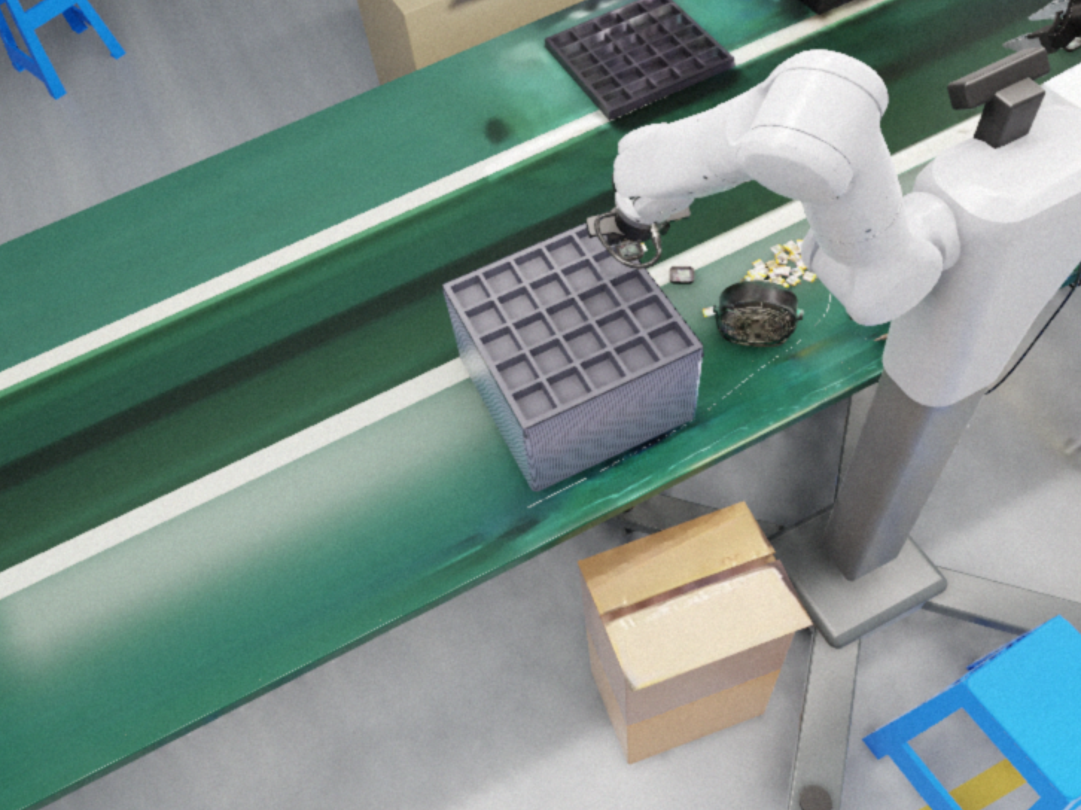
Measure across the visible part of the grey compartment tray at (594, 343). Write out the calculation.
True size ~ 28.6 cm
Opposite edges: (484, 361), (650, 278)
Size in the image = sqrt((650 - 484)**2 + (361 - 278)**2) = 186 px
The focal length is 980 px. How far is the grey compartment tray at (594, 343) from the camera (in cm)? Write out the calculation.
Depth = focal length * true size / size in the image = 980 * 28.6 / 186 = 150.7 cm
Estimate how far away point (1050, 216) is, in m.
1.06
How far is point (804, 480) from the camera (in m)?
2.29
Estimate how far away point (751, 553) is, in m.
1.58
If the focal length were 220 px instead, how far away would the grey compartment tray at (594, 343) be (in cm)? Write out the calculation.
Depth = focal length * true size / size in the image = 220 * 28.6 / 186 = 33.8 cm
